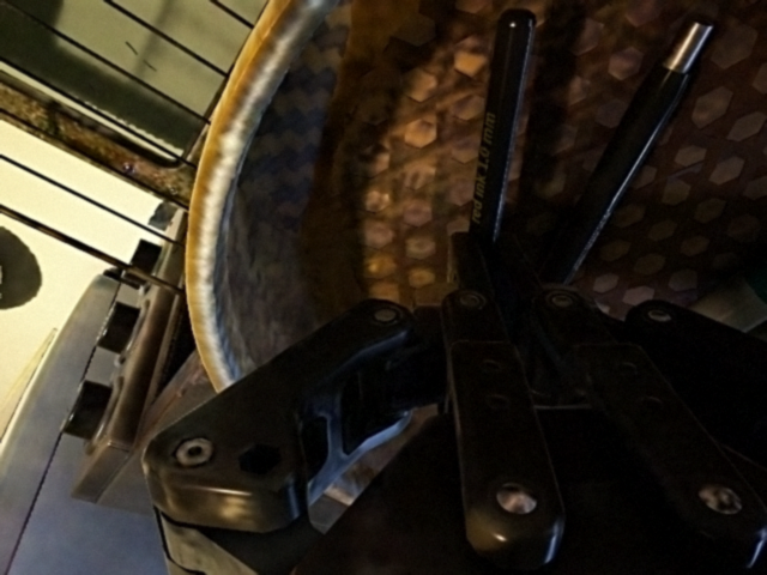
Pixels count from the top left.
[request] How far are the gripper fingertips from the wire rack at pixel <113, 262>? In m, please. Leave out the unit.
[reply] 0.242
